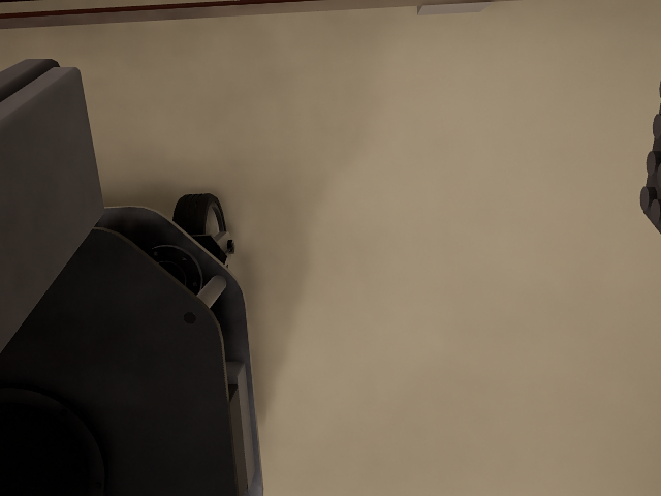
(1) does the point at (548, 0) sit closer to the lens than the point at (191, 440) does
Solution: no
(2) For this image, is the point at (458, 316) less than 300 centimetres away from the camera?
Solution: yes
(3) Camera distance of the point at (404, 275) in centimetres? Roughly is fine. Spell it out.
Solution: one hundred seventeen centimetres
